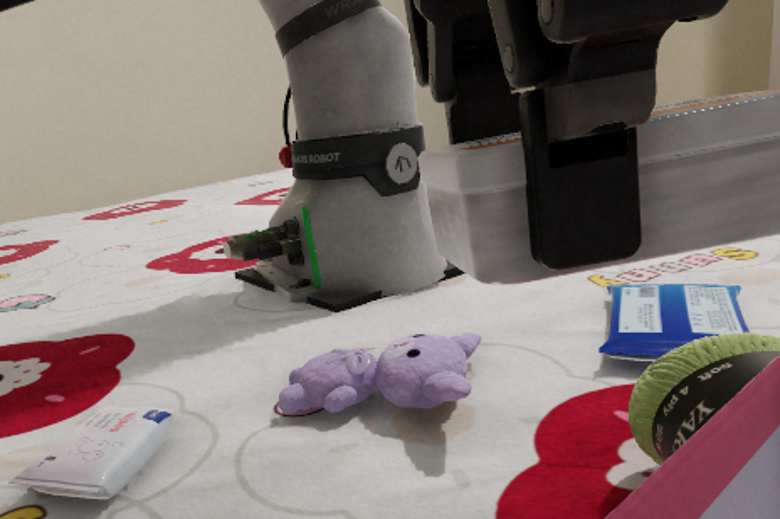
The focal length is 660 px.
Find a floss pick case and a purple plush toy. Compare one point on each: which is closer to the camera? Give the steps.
Floss pick case: pixel (779, 165), depth ≈ 14.4 cm
Purple plush toy: pixel (350, 380), depth ≈ 38.1 cm
Comparison: 14.4 < 38.1
Closer to the camera: floss pick case
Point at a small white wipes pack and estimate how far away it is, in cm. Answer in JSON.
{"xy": [125, 435], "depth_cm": 35.1}
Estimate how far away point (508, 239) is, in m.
0.146
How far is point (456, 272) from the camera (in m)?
0.620
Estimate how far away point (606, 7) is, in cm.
10.3
